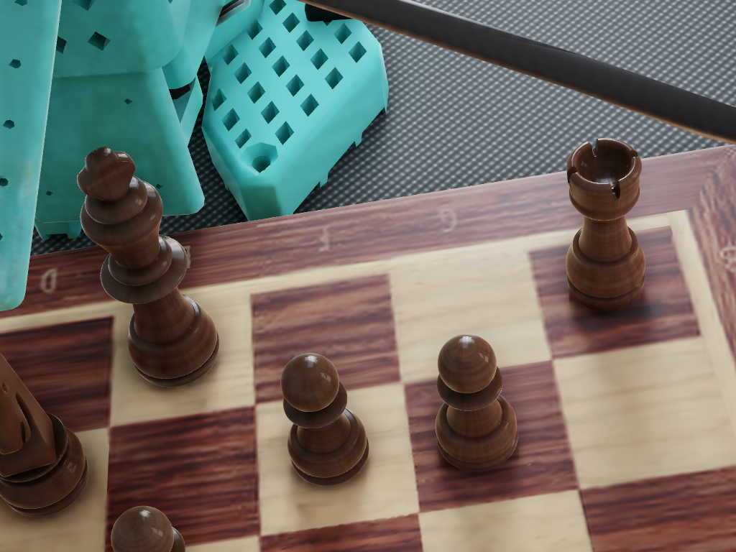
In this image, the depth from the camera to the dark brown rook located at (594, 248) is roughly 27.9 cm.
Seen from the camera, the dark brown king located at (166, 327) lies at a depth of 28.2 cm.
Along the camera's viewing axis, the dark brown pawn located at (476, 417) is 26.1 cm out.
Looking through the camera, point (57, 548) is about 27.1 cm away.
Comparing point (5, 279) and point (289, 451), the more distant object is point (289, 451).
